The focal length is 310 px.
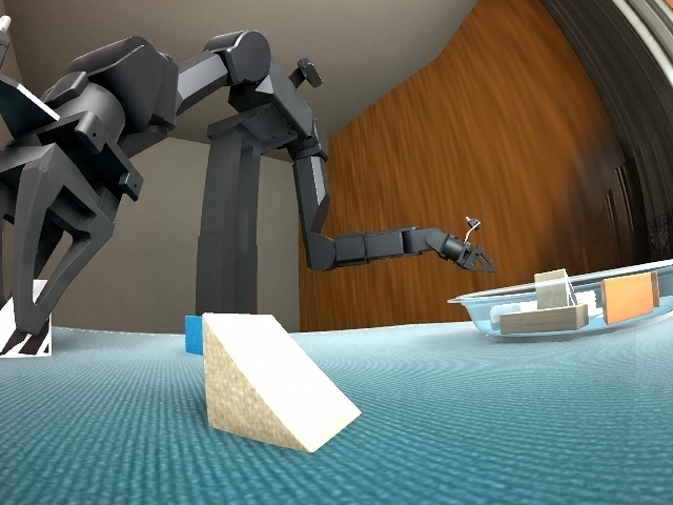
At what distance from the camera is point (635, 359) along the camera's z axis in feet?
0.213

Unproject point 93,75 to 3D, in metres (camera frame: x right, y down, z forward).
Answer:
(-0.147, -0.107, 0.122)

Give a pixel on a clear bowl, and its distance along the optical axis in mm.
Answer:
[551,306], 140 mm

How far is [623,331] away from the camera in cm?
11.7

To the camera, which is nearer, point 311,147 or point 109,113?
point 109,113

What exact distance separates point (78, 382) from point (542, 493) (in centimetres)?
12.7

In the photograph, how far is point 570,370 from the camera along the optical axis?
78 millimetres

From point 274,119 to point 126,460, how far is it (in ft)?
2.575

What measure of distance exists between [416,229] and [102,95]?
2.524 ft

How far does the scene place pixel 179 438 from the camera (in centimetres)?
4.9

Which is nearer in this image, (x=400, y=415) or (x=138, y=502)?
(x=138, y=502)

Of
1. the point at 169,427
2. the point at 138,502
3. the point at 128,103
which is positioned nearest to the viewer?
the point at 138,502

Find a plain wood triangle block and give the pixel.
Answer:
(259, 383)

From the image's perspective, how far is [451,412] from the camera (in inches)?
2.55

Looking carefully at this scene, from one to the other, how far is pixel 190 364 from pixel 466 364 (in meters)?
0.140

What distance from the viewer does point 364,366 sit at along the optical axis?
14.7 cm

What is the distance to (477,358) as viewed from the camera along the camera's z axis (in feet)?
0.451

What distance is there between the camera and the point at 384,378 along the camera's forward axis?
116mm

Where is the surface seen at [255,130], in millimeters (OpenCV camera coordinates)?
(-218, -325, 758)
